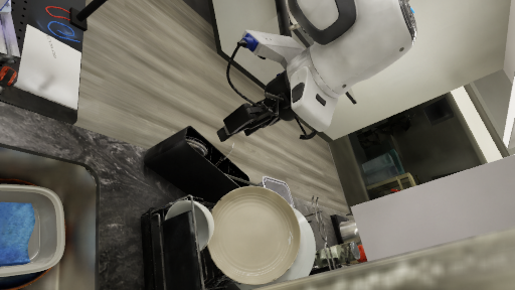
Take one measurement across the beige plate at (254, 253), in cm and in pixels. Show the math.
Real span ≈ 22.6 cm
Opposite edges: (253, 186), (253, 284)
Span in pixels = 284 − 186 = 98 px
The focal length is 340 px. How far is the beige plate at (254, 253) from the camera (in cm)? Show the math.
Depth = focal length × real span / span in pixels = 340 × 22.6 / 98 = 78.4 cm
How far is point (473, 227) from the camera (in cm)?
54.2
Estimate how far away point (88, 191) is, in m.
0.75
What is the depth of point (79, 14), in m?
1.01
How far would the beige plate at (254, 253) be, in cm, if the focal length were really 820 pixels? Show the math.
Depth = focal length × real span / span in pixels = 820 × 22.6 / 98 = 189.1 cm
